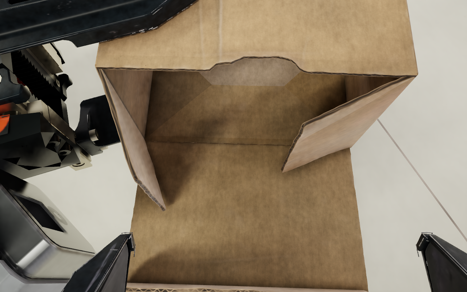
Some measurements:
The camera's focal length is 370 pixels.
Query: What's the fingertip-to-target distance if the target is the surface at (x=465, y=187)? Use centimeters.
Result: 22.5
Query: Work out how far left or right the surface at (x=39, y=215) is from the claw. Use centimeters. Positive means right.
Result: -9.3
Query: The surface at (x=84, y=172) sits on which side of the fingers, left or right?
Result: left
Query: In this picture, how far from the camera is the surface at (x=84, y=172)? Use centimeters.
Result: 27.4
